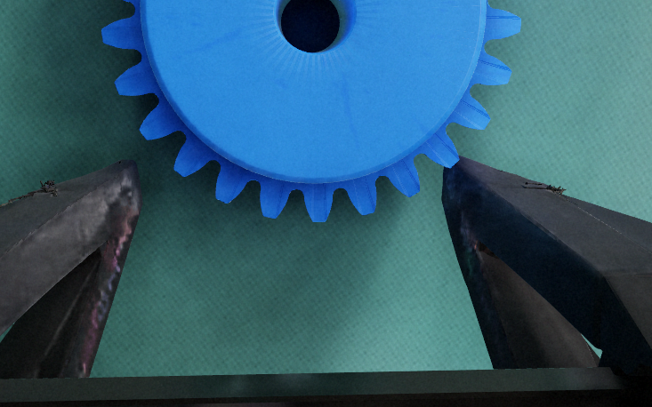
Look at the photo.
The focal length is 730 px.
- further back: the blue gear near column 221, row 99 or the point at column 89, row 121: The point at column 89, row 121.
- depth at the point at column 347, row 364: 188 mm.
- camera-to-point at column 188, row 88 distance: 128 mm.
